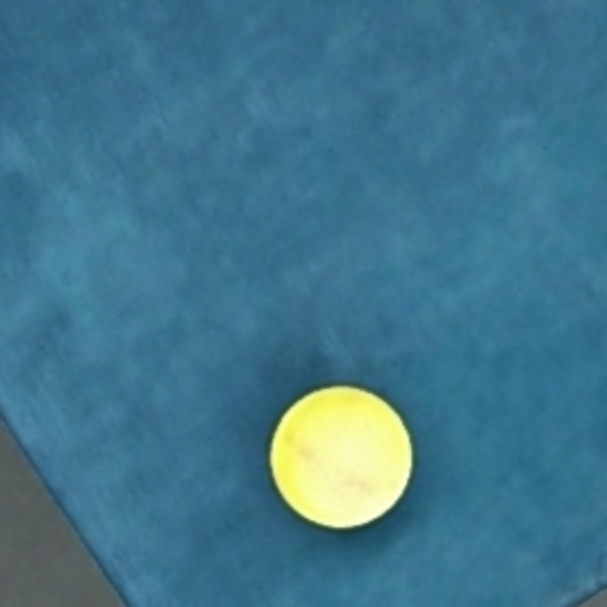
**Guess how far pixel (276, 462) is from the lens. Round it.**
1.3 m or so.

**Give me the depth of the yellow ball at pixel (353, 448). Round it.**
Its depth is about 1.3 m.

**Find the depth of pixel (364, 501). Round it.**
Its depth is about 1.3 m.

**Say the depth of pixel (362, 423). Round it.**
Somewhere near 1.3 m.

